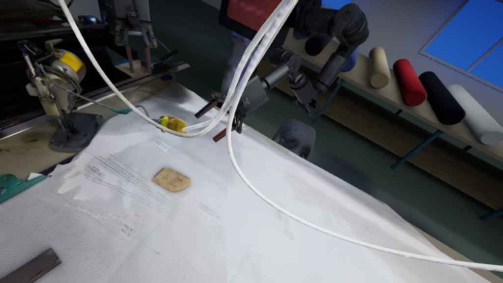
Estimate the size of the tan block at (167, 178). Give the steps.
Actual size: about 12.7 cm
Edge pixels: (157, 173), (186, 187)
Apparent size = sqrt((186 - 157)^2 + (187 - 173)^2) = 32 px
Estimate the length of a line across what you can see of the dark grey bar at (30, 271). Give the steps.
Actual size: about 5.1 cm
Edge pixels: (25, 263), (36, 280)
Apparent size = sqrt((36 - 25)^2 + (280 - 263)^2) = 20 px
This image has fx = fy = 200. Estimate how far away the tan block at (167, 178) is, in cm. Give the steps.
Distance = focal length * actual size / apparent size = 200 * 12.7 / 32 = 79.4 cm
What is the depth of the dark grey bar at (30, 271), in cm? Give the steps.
Distance = focal length * actual size / apparent size = 200 * 5.1 / 20 = 51.0 cm
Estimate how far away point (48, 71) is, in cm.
60.8
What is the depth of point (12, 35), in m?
0.966
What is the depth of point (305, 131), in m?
1.574
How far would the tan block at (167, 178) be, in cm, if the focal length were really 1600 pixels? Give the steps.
Distance = focal length * actual size / apparent size = 1600 * 12.7 / 32 = 635.0 cm
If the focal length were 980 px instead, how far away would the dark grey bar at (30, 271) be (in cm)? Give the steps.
Distance = focal length * actual size / apparent size = 980 * 5.1 / 20 = 249.9 cm
